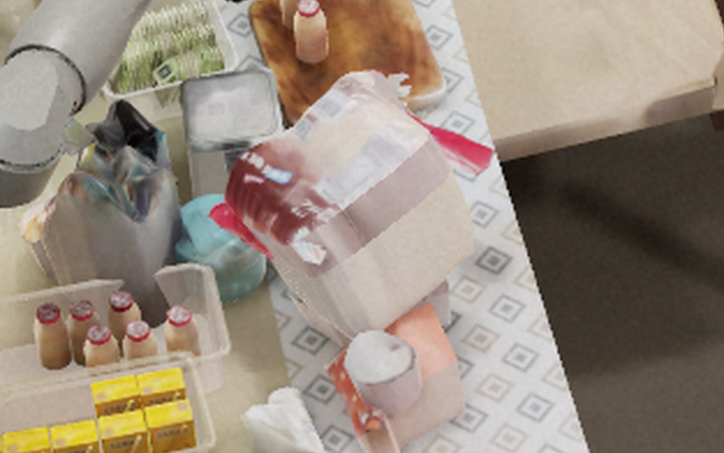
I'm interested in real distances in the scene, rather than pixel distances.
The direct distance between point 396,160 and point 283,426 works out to 0.31 meters.
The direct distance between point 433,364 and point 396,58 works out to 0.51 meters.
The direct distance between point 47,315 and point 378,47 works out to 0.58 meters.
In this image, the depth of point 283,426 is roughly 4.16 meters.
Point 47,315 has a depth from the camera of 4.22 meters.
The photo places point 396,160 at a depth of 4.16 meters.
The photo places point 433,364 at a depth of 4.16 meters.
